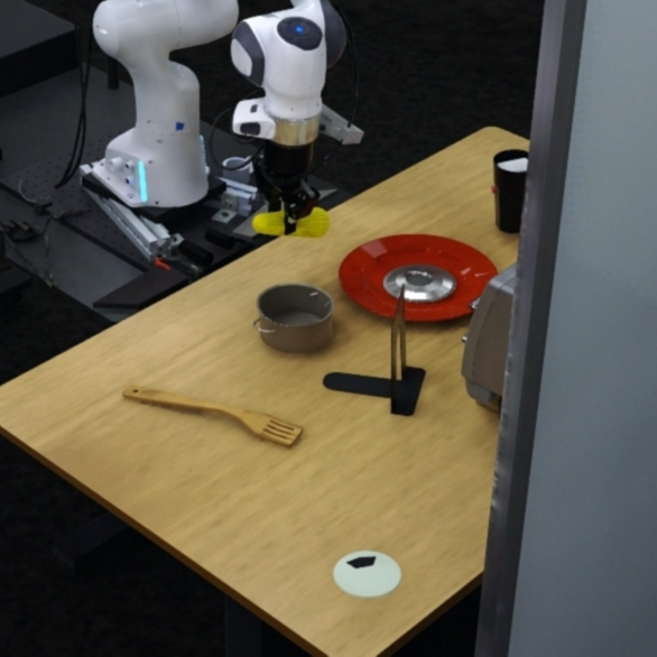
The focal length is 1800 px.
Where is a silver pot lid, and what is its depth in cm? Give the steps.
Position in the image: (427, 276)
Opposite edges: (383, 283), (456, 283)
Apparent size = 456 - 383 = 73 px
Real size ≈ 11.6 cm
Distance from the camera = focal length × real size / apparent size = 1800 × 11.6 / 73 = 286.0 cm
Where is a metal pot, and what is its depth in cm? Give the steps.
Position in the image: (297, 313)
Opposite edges: (259, 314), (331, 321)
Apparent size = √((331 - 259)² + (321 - 314)²) = 72 px
Real size ≈ 11.2 cm
Distance from the camera = focal length × real size / apparent size = 1800 × 11.2 / 72 = 280.0 cm
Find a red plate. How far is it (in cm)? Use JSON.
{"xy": [441, 250], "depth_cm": 296.7}
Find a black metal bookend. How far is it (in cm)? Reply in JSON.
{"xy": [385, 387], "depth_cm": 266.2}
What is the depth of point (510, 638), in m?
2.329
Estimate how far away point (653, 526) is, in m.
2.540
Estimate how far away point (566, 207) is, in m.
1.992
